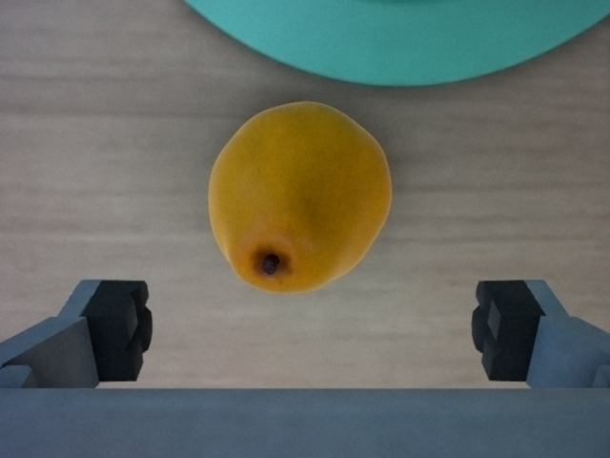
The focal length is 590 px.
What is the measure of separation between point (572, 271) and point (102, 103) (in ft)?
0.756

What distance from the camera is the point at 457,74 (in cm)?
22.9

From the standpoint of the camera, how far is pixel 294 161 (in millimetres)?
196

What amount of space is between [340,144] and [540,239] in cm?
12.7

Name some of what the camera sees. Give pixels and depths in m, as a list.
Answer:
- orange yellow fruit (331,191): 0.196 m

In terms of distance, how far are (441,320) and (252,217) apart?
145 millimetres

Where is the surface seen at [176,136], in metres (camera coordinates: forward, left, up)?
(0.254, 0.055, 0.040)

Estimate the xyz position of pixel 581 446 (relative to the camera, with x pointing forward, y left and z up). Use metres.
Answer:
(0.080, -0.038, -0.029)

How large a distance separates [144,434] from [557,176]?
9.17 inches

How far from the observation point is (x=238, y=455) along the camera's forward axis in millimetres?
78

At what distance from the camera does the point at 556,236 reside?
276 millimetres

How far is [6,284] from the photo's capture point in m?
0.285

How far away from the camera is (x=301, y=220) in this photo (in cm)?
18.6

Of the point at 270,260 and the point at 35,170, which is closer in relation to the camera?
the point at 270,260

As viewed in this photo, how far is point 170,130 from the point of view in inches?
9.94

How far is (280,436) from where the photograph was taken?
0.265ft

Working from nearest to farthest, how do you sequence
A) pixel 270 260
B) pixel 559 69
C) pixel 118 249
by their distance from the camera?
pixel 270 260 → pixel 559 69 → pixel 118 249

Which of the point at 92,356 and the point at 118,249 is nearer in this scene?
the point at 92,356
